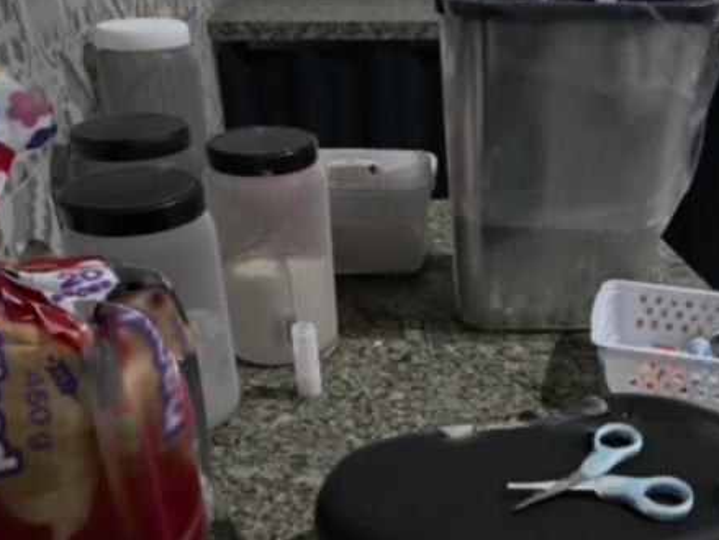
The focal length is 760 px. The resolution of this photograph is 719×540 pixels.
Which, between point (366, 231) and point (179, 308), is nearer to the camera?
point (179, 308)

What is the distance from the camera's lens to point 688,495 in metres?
0.36

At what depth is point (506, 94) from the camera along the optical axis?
0.59 metres

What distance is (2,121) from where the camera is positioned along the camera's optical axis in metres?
0.42

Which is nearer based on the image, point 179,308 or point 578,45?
point 179,308

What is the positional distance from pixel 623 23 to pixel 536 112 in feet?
0.29

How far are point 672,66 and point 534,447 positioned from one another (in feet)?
1.08

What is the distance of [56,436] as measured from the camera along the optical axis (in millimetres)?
357

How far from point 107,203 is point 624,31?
0.38 m

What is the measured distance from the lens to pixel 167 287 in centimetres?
40.7

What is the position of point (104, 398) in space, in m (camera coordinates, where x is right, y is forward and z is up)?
(-0.113, 0.352, -0.058)

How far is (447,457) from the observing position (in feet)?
1.34

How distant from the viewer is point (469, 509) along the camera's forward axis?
0.37 m

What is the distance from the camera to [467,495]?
37.9cm

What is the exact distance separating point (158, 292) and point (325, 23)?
1107mm

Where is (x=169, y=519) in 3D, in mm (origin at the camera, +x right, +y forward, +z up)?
(-98, 401, -131)

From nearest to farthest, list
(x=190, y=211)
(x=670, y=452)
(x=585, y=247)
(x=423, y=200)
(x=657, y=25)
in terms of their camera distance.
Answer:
1. (x=670, y=452)
2. (x=190, y=211)
3. (x=657, y=25)
4. (x=585, y=247)
5. (x=423, y=200)
